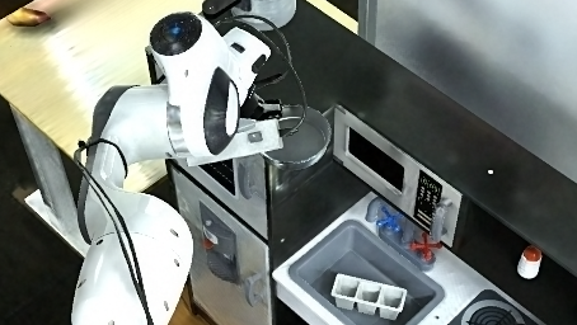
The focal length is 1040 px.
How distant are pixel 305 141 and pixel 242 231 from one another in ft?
1.250

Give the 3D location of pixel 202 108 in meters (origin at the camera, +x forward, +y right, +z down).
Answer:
(1.284, -0.105, -0.066)

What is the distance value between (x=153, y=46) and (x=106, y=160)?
0.155 m

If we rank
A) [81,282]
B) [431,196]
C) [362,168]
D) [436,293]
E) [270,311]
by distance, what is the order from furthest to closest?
1. [270,311]
2. [436,293]
3. [362,168]
4. [431,196]
5. [81,282]

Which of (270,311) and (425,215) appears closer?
(425,215)

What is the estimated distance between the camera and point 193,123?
128.3 cm

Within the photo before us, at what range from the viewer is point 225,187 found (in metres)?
1.906

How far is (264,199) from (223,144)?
1.658ft

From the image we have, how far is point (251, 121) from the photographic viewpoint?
1414 mm

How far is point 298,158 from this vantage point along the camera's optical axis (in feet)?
5.270

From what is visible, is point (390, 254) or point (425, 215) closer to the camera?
point (425, 215)

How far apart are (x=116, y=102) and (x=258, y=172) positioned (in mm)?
484

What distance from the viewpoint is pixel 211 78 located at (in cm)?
130.5

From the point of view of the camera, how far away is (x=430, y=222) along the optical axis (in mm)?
1740

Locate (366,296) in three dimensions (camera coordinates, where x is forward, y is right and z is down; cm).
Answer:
(198.4, 15.0, 25.7)

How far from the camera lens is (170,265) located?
1.099 m

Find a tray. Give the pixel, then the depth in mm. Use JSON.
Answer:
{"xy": [365, 295], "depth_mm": 1983}

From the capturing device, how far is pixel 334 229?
201.5 cm
